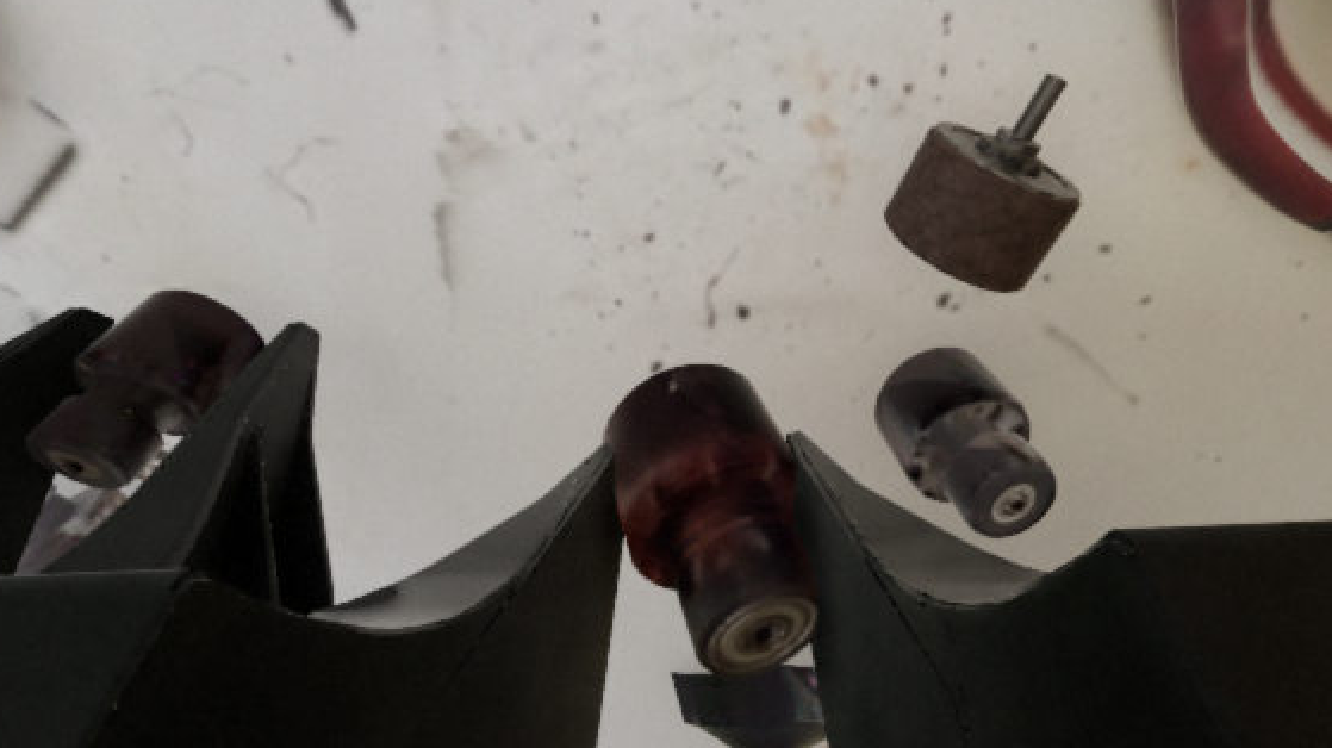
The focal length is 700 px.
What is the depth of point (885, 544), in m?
0.080
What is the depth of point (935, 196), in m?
0.152
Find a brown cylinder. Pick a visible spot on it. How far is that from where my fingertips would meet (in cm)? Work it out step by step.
Where the fingertips would meet: at (701, 430), depth ≈ 13.9 cm
Brown cylinder: at (956, 175), depth ≈ 14.8 cm
Ahead = object depth − fingertip depth = 14.8 − 13.9 = 0.9 cm
Right of the fingertips ≈ 5.3 cm
Down from the fingertips ≈ -5.1 cm
Straight-line distance = √(ahead² + right² + down²) = √(0.9² + 5.3² + (-5.1)²) = 7.4 cm
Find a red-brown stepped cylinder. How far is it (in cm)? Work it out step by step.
Position in the image: (735, 475)
Opposite edges: (681, 366), (745, 676)
Apparent span = √((745 − 681)² + (676 − 366)²) = 317 px
Physical span ≈ 5.3 cm
Depth = focal length × physical span / apparent span = 700 × 5.3 / 317 = 11.7 cm
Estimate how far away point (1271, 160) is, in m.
0.166
